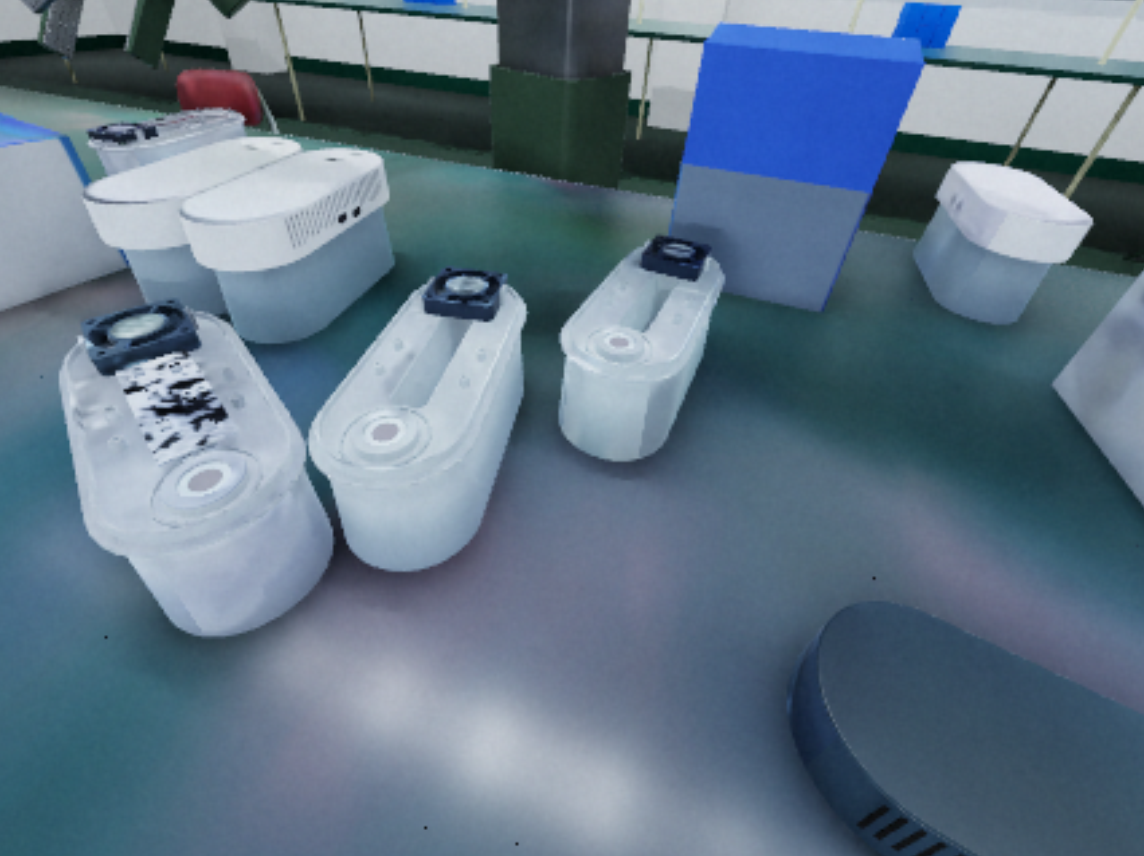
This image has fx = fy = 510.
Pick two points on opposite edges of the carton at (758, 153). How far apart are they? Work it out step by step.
Physical size ≈ 13.4 cm
Edge pixels: (688, 139), (877, 177)
Size in the image = √((877 − 688)² + (177 − 139)²) = 193 px
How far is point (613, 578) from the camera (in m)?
0.226
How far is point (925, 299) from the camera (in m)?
0.452
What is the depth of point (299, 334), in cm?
35.1
